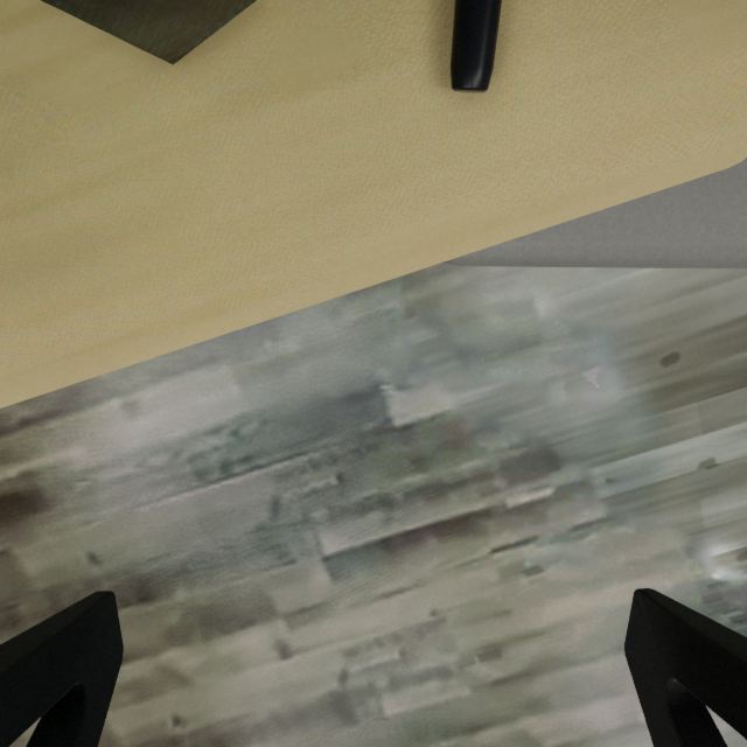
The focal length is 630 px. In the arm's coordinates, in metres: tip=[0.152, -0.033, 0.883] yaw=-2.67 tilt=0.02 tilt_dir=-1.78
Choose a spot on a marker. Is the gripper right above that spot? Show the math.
Marker: pixel (474, 75)
Spot straight below the gripper: (355, 207)
Error right in the image ≈ 0.041 m
Error up in the image ≈ 0.105 m
Image right, in the arm's axes = (cos(yaw), sin(yaw)) = (cos(-2.67), sin(-2.67)) = (-0.891, -0.454)
Image up, in the arm's axes = (-sin(yaw), cos(yaw)) = (0.454, -0.891)
Move = error right * image right + error up * image up = 0.041 * (-0.891, -0.454) + 0.105 * (0.454, -0.891) = (0.011, -0.112) m
Target = tip + move = (0.152, -0.033) + (0.011, -0.112) = (0.163, -0.145) m
Length of the move = sqrt(0.011^2 + (-0.112)^2) = 0.113 m
Lined up (within 0.02 m)? 0.113 >= 0.02, so no
